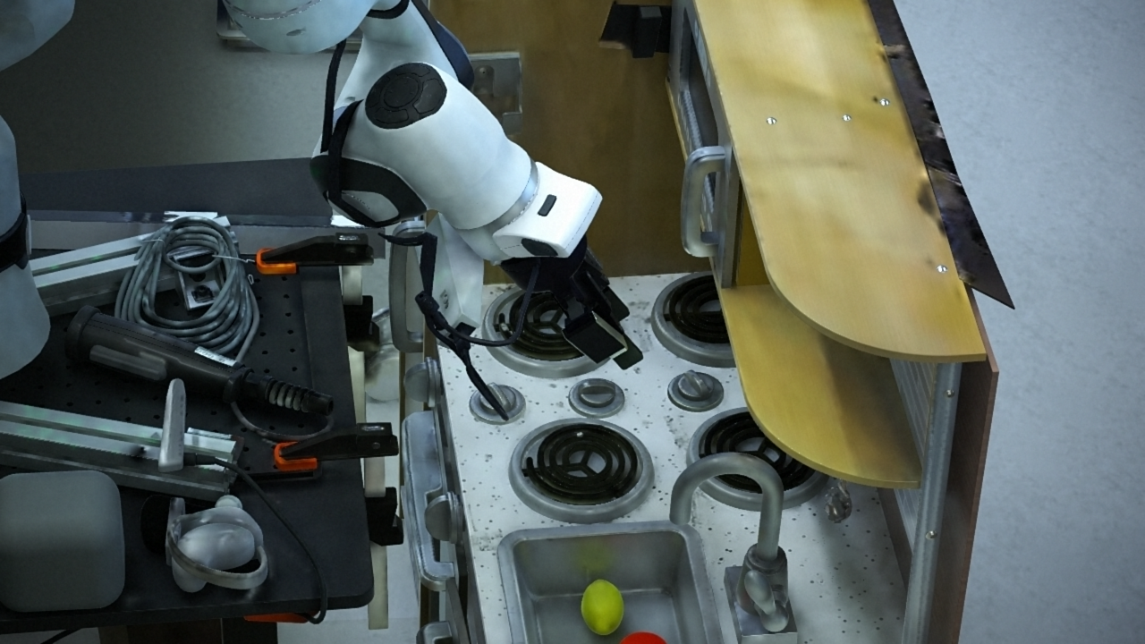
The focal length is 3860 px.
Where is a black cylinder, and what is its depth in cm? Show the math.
Position in the image: (101, 335)
Opposite edges: (67, 329), (334, 405)
Span in pixels = sqrt((334 - 67)^2 + (405 - 329)^2) = 278 px
Real span ≈ 25.6 cm
Depth = focal length * real span / span in pixels = 3860 * 25.6 / 278 = 355.5 cm
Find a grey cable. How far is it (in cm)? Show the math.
Position in the image: (135, 296)
Opposite edges: (134, 257), (256, 302)
Span in pixels = sqrt((256 - 134)^2 + (302 - 257)^2) = 130 px
Real span ≈ 11.9 cm
Depth = focal length * real span / span in pixels = 3860 * 11.9 / 130 = 353.3 cm
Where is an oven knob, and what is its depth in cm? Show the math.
Position in the image: (435, 524)
Opposite edges: (440, 496), (440, 540)
Span in pixels = 540 - 496 = 44 px
Real span ≈ 4.4 cm
Depth = focal length * real span / span in pixels = 3860 * 4.4 / 44 = 386.0 cm
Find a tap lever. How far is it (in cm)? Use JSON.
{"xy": [755, 582], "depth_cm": 337.2}
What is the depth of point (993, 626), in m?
4.279
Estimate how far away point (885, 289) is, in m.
3.166
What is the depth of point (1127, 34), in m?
5.136
